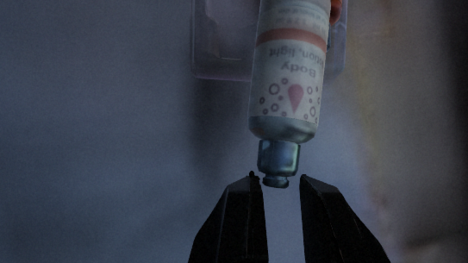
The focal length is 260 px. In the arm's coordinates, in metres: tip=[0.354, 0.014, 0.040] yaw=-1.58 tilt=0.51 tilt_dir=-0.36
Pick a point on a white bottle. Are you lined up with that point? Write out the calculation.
White bottle: at (288, 39)
Spot straight below the gripper: (273, 178)
Gap right in the picture ≈ -0.001 m
Gap up in the picture ≈ 0.052 m
Picture right, in the arm's axes = (cos(yaw), sin(yaw)) = (cos(-1.58), sin(-1.58)) = (-0.009, -1.000)
Picture up, in the arm's axes = (-sin(yaw), cos(yaw)) = (1.000, -0.009)
Move = gap right × picture right + gap up × picture up = -0.001 × (-0.009, -1.000) + 0.052 × (1.000, -0.009) = (0.052, 0.001) m
Goal = tip + move = (0.354, 0.014) + (0.052, 0.001) = (0.406, 0.015) m
Distance to move = √(0.052² + 0.001²) = 0.052 m
Lined up (within 0.02 m)? 0.052 ≥ 0.02, so no
